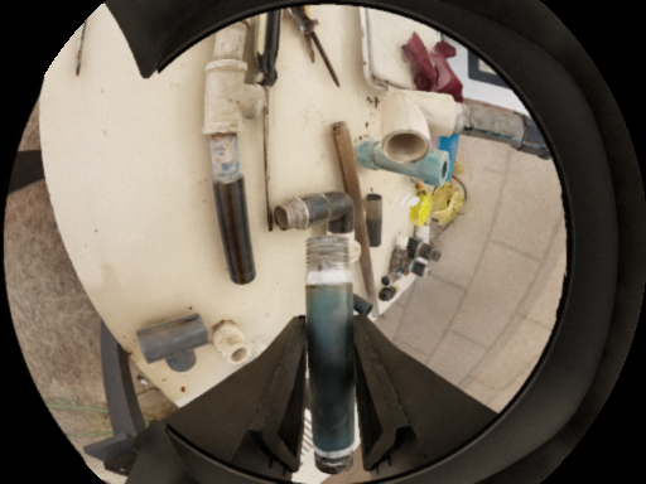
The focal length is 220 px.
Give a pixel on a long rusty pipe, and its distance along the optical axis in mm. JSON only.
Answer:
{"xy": [342, 143], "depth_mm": 233}

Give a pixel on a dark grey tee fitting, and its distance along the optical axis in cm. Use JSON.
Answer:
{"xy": [179, 356], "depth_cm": 15.7}

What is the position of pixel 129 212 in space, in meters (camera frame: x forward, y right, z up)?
(0.123, -0.145, 0.022)

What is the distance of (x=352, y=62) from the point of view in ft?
0.706

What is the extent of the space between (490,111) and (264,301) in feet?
0.936

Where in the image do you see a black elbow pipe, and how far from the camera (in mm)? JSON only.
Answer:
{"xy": [328, 203], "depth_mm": 232}

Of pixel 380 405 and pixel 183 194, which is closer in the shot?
pixel 380 405

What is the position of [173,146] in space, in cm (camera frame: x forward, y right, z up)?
(13.2, -11.3, 7.2)

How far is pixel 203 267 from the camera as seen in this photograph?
0.618 feet

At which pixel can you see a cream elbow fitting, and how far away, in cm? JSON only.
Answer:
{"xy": [403, 119], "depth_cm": 9.4}

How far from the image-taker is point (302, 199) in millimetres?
216

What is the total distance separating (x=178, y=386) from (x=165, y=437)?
1.001 feet

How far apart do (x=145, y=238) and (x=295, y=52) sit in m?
0.218

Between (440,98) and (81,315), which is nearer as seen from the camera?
(440,98)

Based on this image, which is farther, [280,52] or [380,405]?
[280,52]

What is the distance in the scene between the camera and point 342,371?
8.1 cm

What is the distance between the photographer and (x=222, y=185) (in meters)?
0.150

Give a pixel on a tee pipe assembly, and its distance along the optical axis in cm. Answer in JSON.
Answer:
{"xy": [240, 97], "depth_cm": 12.7}

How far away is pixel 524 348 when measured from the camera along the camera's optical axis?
523 millimetres

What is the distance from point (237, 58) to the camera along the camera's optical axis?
0.370 ft

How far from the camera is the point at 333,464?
70 mm

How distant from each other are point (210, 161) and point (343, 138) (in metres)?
0.143

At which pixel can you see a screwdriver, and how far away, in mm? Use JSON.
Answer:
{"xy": [264, 23], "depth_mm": 116}
